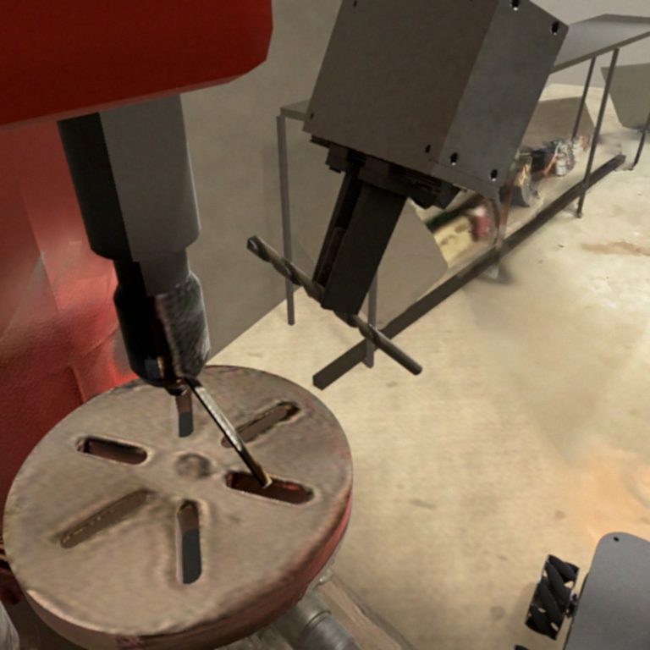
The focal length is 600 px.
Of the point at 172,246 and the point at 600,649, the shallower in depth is the point at 172,246.
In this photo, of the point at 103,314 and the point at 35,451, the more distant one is the point at 103,314.
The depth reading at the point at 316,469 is 0.36 m.
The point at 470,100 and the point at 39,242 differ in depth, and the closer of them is the point at 470,100.
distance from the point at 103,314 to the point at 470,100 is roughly 0.61 m
